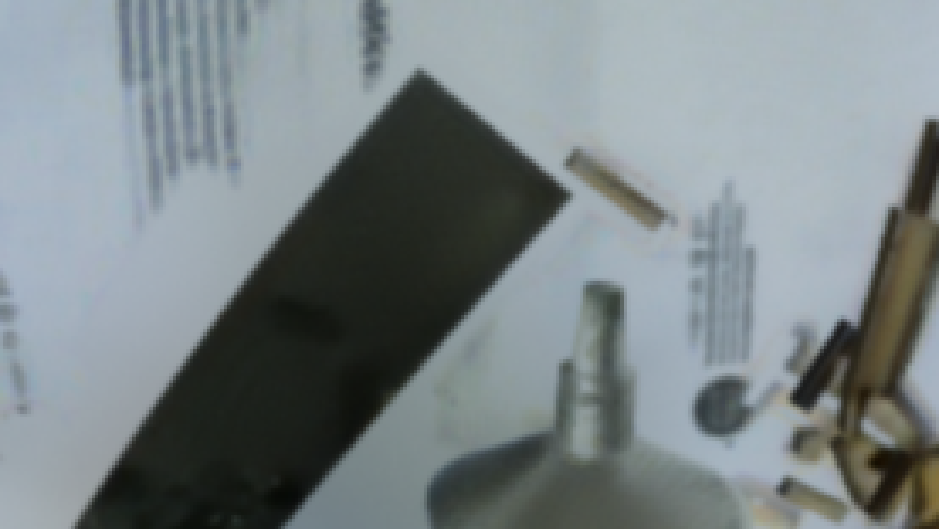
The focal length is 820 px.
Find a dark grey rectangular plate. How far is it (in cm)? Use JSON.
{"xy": [276, 388], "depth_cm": 10.0}
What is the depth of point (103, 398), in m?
0.10
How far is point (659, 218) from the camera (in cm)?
10.0
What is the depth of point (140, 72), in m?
0.09
